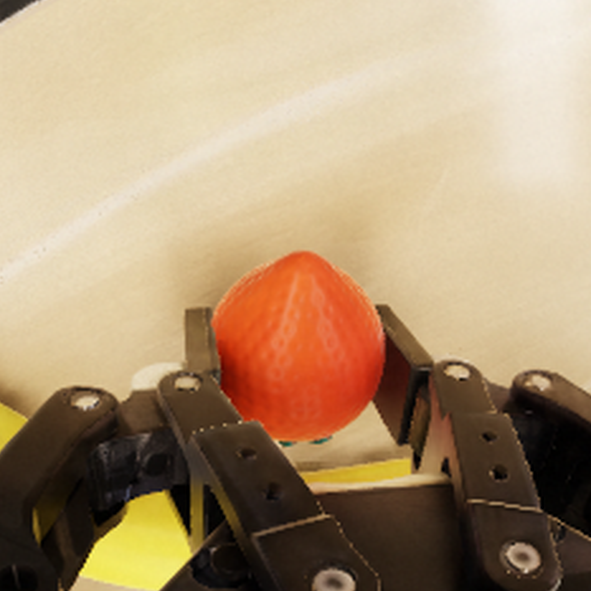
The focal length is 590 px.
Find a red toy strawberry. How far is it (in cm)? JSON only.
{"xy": [305, 386], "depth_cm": 12.7}
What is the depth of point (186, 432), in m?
0.098
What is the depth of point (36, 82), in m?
0.135
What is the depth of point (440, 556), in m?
0.076
